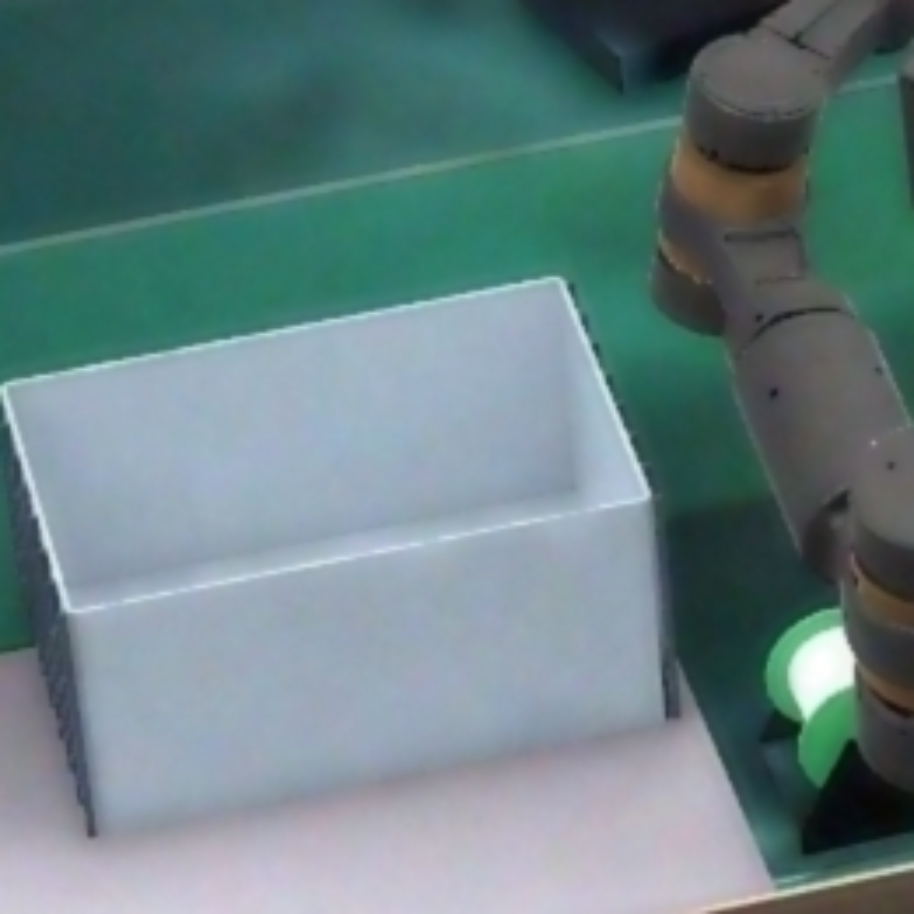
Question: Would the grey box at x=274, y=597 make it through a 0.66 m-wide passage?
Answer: yes

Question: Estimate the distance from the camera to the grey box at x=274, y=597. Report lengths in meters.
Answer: about 4.07 m

